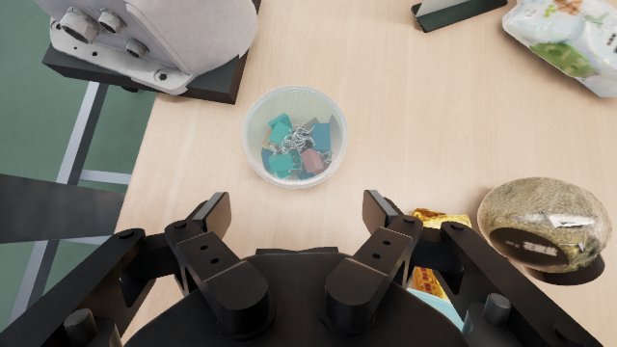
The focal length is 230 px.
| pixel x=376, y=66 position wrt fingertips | 10 cm to the right; 10 cm up; 17 cm forward |
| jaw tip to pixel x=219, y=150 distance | 15 cm |
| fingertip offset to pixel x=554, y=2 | 31 cm to the right; 18 cm up; 17 cm forward |
